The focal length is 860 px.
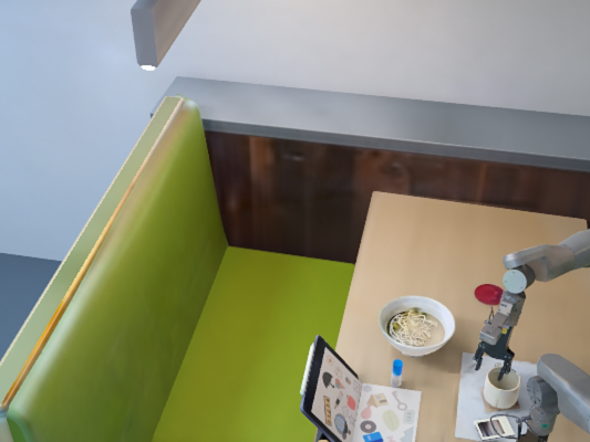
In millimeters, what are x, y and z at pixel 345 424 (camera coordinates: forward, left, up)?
(2107, -125, -502)

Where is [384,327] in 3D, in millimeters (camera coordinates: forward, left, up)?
(2310, -242, -288)

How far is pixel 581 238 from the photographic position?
218.5cm

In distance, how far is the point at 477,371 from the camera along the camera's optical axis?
2278 mm

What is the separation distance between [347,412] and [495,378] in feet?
1.315

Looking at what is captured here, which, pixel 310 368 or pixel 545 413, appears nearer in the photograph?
pixel 545 413

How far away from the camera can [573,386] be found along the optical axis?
1654 mm

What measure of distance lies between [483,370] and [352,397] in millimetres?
372

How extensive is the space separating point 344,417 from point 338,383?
0.284 feet

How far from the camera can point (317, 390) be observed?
2077 mm

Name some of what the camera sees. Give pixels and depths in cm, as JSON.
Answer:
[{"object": "cream mug", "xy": [495, 395], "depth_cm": 213.7}, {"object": "white bowl", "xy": [406, 319], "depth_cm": 234.3}, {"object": "red disc", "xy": [490, 296], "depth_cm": 251.3}, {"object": "black tablet", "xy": [304, 410], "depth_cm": 200.4}]

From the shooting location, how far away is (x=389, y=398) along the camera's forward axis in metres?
2.206

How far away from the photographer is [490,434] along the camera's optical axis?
210.0 cm

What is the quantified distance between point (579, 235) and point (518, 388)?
42.3 cm

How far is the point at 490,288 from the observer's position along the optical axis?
2541mm

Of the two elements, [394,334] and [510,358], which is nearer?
[510,358]

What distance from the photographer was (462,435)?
210.9 centimetres

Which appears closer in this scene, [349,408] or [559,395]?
[559,395]
